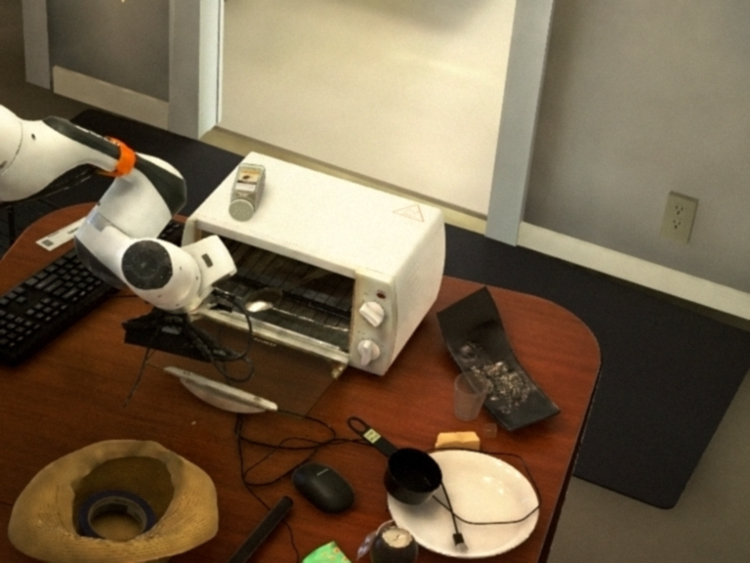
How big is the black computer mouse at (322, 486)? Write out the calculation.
True size ≈ 10.0 cm
Edges: (301, 465), (347, 511)
Size in pixels = √((347 − 301)² + (511 − 465)²) = 65 px
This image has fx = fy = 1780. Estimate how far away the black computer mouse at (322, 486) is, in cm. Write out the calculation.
Depth = focal length × true size ÷ size in pixels = 1780 × 10.0 ÷ 65 = 273.8 cm
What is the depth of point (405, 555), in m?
2.444
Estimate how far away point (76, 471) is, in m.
2.473
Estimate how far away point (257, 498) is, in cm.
257.9
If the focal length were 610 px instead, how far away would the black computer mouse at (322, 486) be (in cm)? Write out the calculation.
Depth = focal length × true size ÷ size in pixels = 610 × 10.0 ÷ 65 = 93.8 cm
